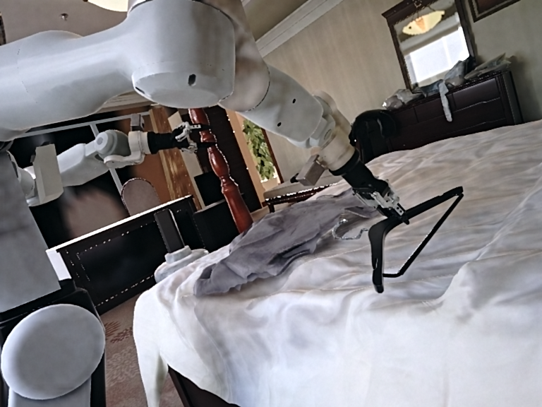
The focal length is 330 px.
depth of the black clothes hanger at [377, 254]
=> 22.0 in
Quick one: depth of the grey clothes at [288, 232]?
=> 34.3 in
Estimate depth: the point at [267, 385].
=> 27.7 in
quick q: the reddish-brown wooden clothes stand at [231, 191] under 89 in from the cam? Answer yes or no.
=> yes
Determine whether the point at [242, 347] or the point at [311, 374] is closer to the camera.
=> the point at [311, 374]
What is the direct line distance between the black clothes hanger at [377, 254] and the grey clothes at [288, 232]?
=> 13.3 in
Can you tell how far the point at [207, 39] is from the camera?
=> 10.4 in
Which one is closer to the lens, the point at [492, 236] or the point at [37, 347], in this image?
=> the point at [37, 347]
